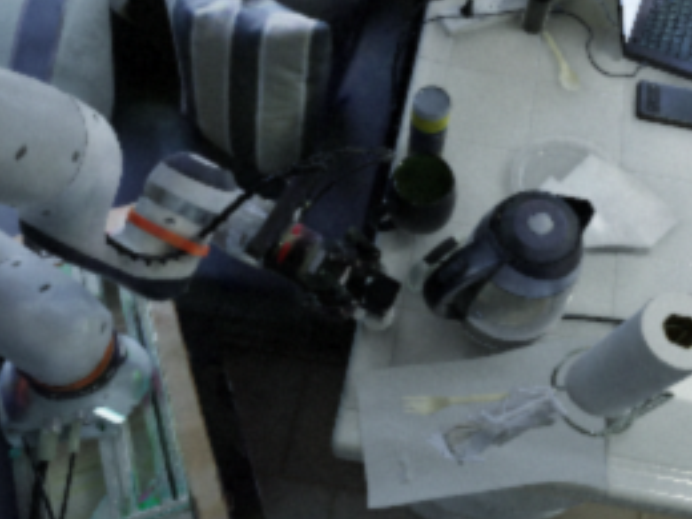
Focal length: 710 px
- What margin of depth does the surface at column 275, row 477 have over the clear plastic lid @ column 557, row 153 in meters? Roughly is fine. Number only.
= 0.71
- Compare the depth of the black laptop @ column 664, row 25 and the striped pillow @ column 267, row 107; which is closer to the camera?
= black laptop
- depth check: the paper sheet @ column 416, row 475 beyond the surface at column 86, row 451? Return a boolean.
= False
- Depth check: which is nearer the camera, the surface at column 302, row 280 or the glass electric kettle @ column 528, row 259?
= glass electric kettle @ column 528, row 259
- Which would the camera see as farther away: the surface at column 102, row 512 or the surface at column 11, row 22?
= surface at column 11, row 22
- Quick one: the surface at column 584, row 211 or the surface at column 22, row 190, which is farther out from the camera?
= surface at column 584, row 211
- Compute the norm of the vector from the surface at column 275, row 477 to the striped pillow @ column 267, row 107. In meters, please. Roughly is fine. Number only.
= 0.93
